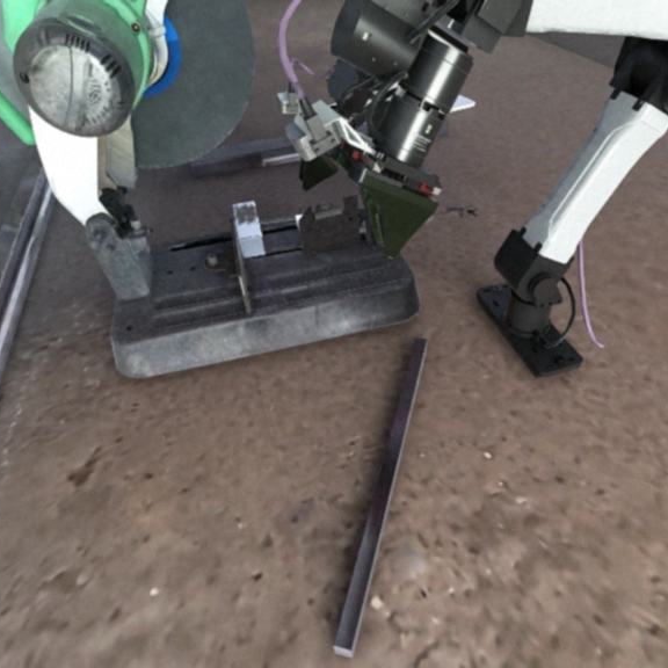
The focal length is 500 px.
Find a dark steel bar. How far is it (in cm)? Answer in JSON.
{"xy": [342, 638], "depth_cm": 44.8}
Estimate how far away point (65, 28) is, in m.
0.438
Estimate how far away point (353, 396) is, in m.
0.688
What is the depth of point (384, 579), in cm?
50.8
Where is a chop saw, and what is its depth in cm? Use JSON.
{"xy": [84, 65], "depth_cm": 44.7}
